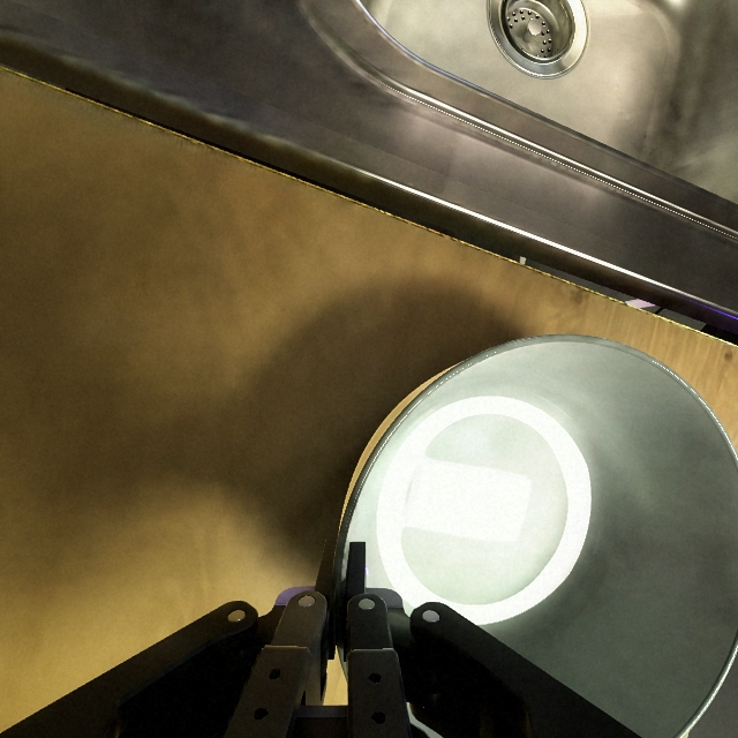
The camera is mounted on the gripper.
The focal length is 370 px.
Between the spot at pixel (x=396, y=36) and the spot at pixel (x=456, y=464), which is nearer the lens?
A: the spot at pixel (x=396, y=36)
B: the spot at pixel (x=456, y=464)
B
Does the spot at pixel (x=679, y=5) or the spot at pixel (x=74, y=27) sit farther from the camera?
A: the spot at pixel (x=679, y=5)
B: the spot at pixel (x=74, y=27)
A
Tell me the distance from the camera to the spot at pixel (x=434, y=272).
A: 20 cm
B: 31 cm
A
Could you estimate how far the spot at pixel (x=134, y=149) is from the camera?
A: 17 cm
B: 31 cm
A
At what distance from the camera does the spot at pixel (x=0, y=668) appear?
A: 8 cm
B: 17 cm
B
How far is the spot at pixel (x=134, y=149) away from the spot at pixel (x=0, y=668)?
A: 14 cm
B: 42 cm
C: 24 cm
C
